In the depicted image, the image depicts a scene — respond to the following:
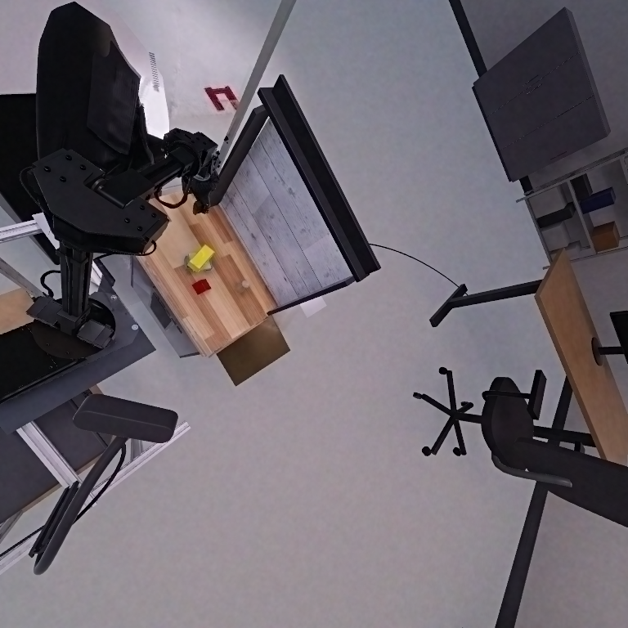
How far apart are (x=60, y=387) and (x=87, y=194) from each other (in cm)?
43.7

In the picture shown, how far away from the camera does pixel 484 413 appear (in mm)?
1518

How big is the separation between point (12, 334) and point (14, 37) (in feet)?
2.280

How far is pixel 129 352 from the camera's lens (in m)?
0.566

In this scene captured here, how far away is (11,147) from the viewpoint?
57.4 centimetres

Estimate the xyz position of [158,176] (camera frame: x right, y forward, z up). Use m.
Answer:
(-0.195, 0.340, 0.173)

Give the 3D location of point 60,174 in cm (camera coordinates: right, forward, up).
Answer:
(-22.4, 23.9, 12.3)

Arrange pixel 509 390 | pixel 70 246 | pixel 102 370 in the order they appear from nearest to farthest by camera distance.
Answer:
pixel 70 246
pixel 102 370
pixel 509 390

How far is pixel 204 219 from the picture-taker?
0.725 m

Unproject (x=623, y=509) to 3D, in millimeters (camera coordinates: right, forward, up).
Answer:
(1292, 1133, -818)

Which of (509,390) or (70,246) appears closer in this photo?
(70,246)

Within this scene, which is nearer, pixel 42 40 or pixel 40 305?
pixel 40 305

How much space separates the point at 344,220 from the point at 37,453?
0.682 m

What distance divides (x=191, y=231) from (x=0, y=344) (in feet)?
1.376

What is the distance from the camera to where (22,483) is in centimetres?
51.7

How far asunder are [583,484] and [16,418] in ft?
6.367

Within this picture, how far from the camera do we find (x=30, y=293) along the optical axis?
0.796m

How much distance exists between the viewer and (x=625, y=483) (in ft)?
3.373

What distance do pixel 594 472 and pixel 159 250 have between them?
1767mm

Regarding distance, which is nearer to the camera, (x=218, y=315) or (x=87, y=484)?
(x=87, y=484)

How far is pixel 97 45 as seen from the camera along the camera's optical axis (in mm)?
670

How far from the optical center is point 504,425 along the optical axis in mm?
1539

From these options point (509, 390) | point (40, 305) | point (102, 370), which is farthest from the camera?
point (509, 390)
